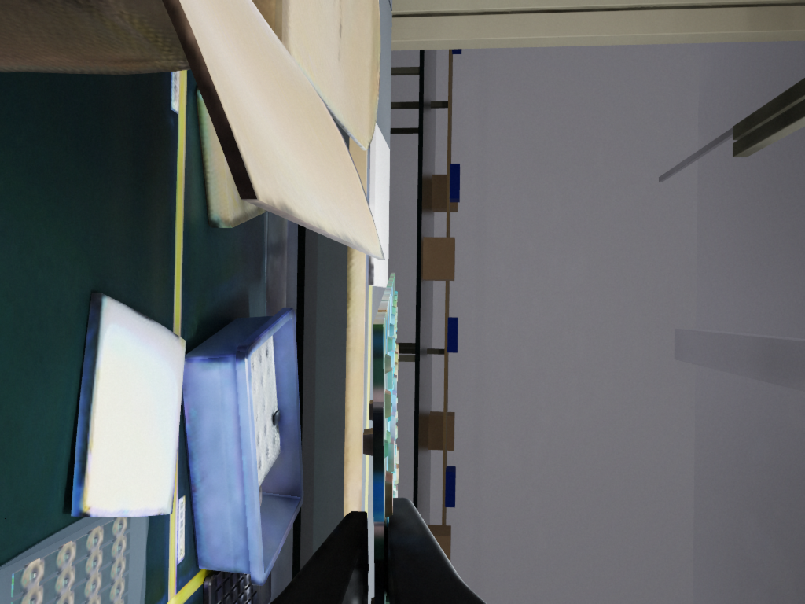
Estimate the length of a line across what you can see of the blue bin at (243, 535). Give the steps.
Real span ≈ 27.2 cm
Edges: (236, 318), (248, 574)
Span in the image = sqrt((248 - 236)^2 + (574 - 318)^2) = 256 px
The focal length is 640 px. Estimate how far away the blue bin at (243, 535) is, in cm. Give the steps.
Depth = focal length * real span / span in the image = 640 * 27.2 / 256 = 68.0 cm
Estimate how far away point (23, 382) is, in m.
0.405
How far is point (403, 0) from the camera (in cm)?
105.0
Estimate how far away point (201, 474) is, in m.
0.645
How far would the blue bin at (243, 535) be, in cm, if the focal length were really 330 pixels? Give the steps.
Depth = focal length * real span / span in the image = 330 * 27.2 / 256 = 35.1 cm
